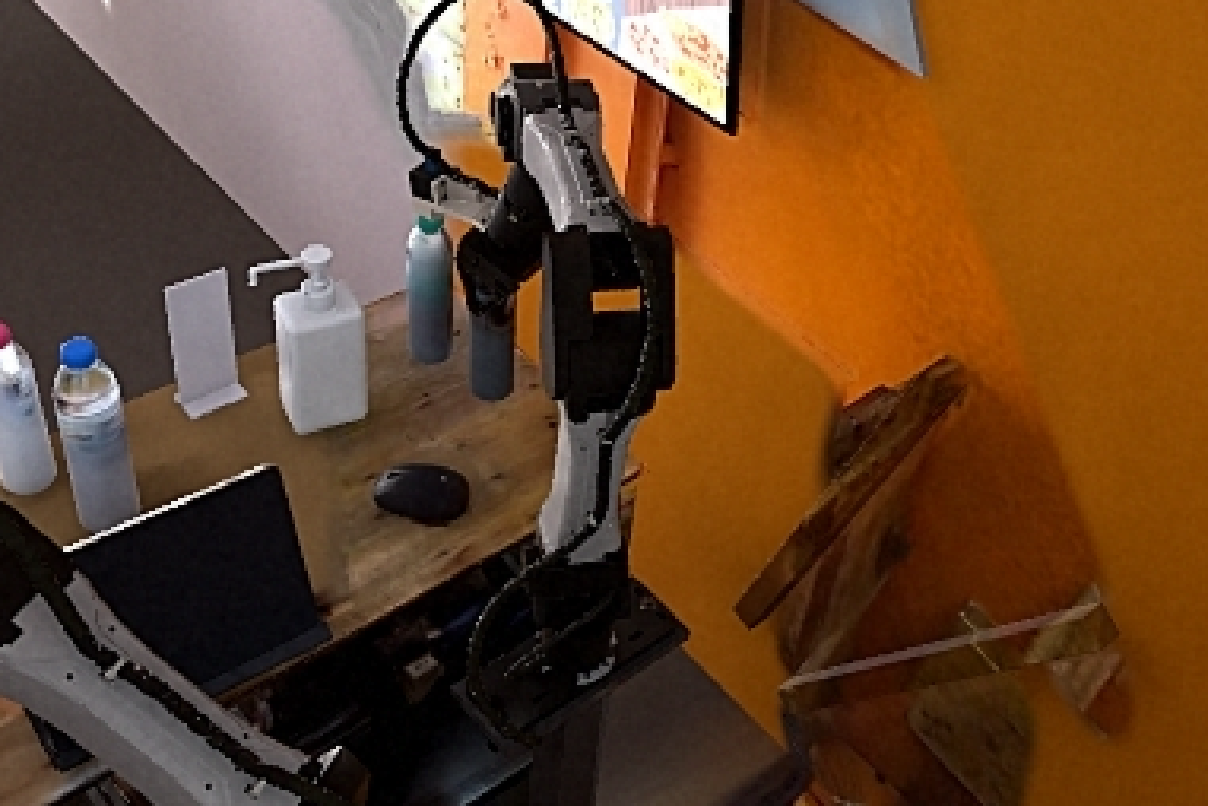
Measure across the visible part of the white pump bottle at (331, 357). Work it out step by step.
Actual size: about 8.2 cm
Edge pixels: (279, 361), (363, 355)
Size in pixels = sqrt((363 - 279)^2 + (361 - 355)^2) = 84 px
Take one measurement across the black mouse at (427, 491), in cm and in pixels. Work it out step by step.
Actual size: about 9.7 cm
Edge pixels: (374, 485), (472, 497)
Size in pixels = sqrt((472 - 374)^2 + (497 - 485)^2) = 99 px
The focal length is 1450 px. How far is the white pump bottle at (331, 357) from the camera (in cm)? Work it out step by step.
Depth = focal length * actual size / size in pixels = 1450 * 8.2 / 84 = 141.5 cm
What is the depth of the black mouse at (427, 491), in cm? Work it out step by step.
Depth = focal length * actual size / size in pixels = 1450 * 9.7 / 99 = 142.1 cm
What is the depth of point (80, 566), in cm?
114.1
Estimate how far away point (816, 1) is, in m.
1.881
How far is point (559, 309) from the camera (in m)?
1.026
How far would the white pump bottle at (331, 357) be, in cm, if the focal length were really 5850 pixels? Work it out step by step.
Depth = focal length * actual size / size in pixels = 5850 * 8.2 / 84 = 571.1 cm
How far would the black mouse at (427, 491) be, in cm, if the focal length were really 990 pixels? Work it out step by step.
Depth = focal length * actual size / size in pixels = 990 * 9.7 / 99 = 97.0 cm
